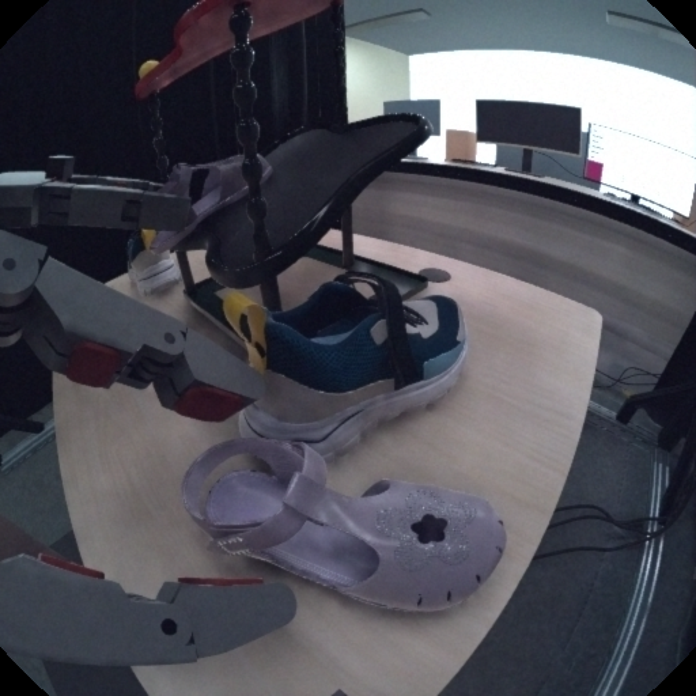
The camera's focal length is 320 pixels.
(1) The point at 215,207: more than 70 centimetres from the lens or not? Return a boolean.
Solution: false
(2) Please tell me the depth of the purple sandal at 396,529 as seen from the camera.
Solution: approximately 12.2 centimetres
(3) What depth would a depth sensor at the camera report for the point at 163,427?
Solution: approximately 23.4 centimetres
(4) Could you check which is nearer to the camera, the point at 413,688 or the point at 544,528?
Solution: the point at 413,688
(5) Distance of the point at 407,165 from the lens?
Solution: approximately 105.4 centimetres
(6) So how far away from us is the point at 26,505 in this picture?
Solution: approximately 64.9 centimetres
